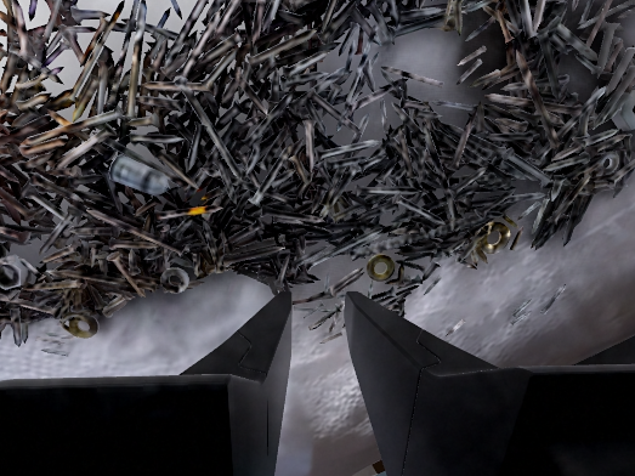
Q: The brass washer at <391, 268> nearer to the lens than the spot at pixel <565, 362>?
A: Yep.
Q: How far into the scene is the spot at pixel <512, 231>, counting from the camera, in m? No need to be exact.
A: 0.14 metres.
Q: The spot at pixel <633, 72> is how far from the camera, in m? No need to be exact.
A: 0.12 metres.
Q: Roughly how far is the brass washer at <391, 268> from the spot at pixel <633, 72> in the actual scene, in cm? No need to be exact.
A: 12 centimetres.
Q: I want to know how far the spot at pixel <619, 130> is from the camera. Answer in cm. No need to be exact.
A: 13 centimetres.
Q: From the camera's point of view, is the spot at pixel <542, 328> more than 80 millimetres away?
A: Yep.
